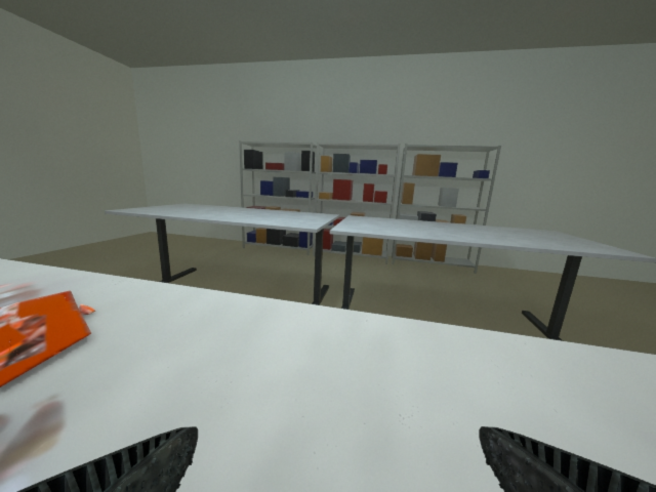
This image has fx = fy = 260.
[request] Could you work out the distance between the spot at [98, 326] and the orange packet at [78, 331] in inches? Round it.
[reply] 2 in
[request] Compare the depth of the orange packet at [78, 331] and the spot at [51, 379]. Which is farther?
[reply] The orange packet at [78, 331]
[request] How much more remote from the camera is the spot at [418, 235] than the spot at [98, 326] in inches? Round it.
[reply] 52 in
